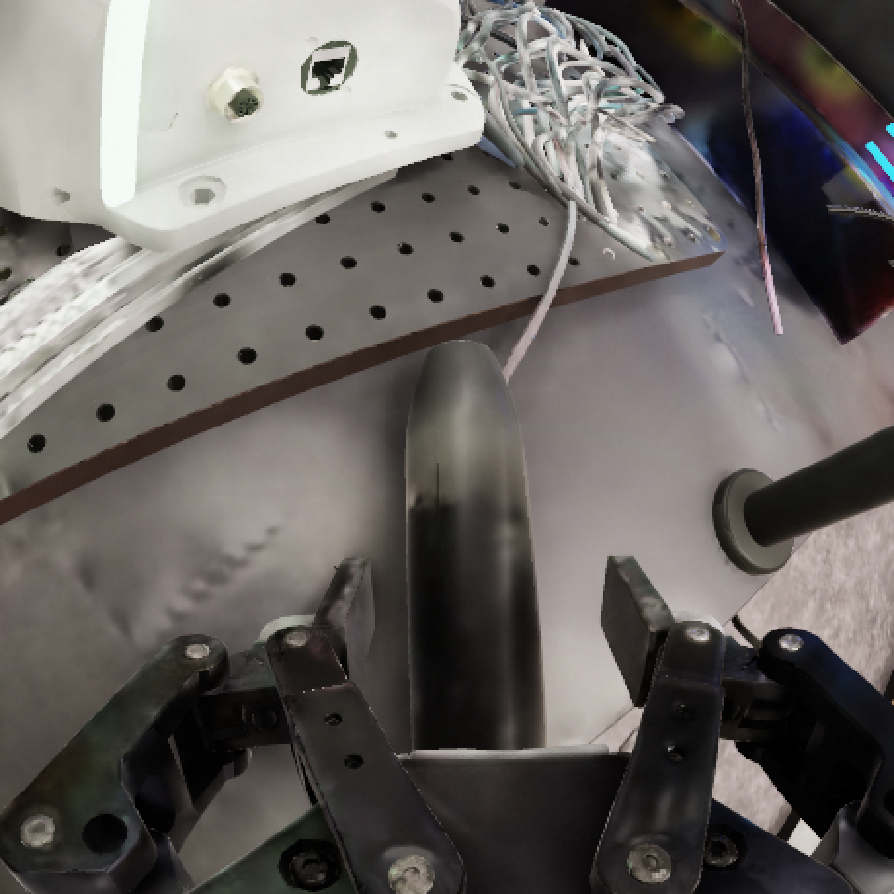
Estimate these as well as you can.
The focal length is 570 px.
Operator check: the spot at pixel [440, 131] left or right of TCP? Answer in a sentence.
To center on the spot at pixel [440, 131], the arm must translate left.
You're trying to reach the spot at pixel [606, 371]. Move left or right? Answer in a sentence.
Relative to my fingers, the spot at pixel [606, 371] is on my right.
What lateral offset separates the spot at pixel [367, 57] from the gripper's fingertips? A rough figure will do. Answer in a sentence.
The arm's lateral step to align the jaws with the spot at pixel [367, 57] is 0.04 m to the left.
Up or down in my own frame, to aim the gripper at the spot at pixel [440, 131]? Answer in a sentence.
For pointing at the spot at pixel [440, 131], the required vertical shift in the gripper frame is up.
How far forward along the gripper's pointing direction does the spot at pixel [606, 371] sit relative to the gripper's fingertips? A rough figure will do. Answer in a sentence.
Depth-wise, along the approach, the spot at pixel [606, 371] lies in front of the fingers by 0.11 m.
